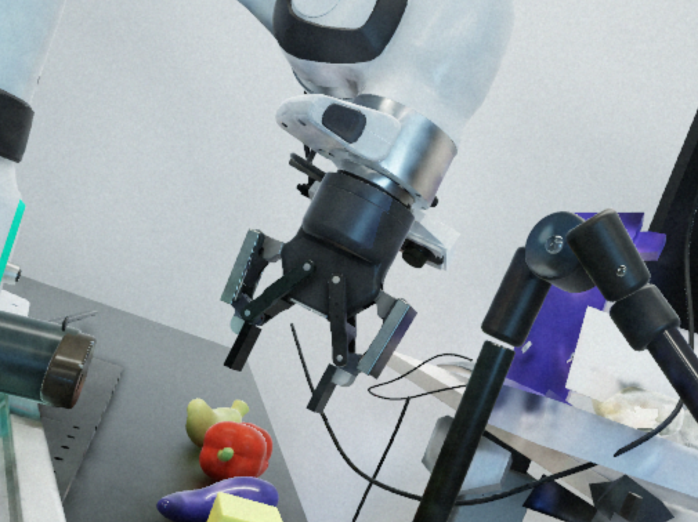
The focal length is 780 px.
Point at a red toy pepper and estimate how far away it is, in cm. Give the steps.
Pixel: (243, 452)
Edge pixels: (201, 450), (272, 450)
Apparent span = 272 - 201 = 71 px
True span: about 5.6 cm
Depth = focal length * true span / apparent span = 780 * 5.6 / 71 = 61.5 cm
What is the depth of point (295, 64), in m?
0.598
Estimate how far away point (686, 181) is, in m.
0.916
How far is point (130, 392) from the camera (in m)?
0.754
